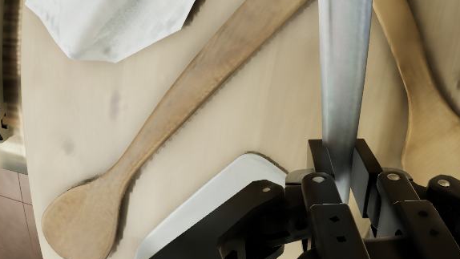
Input: How far are you from the wooden spoon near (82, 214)? Measure from the fingertips. No need to be exact.
Output: Around 22 cm.
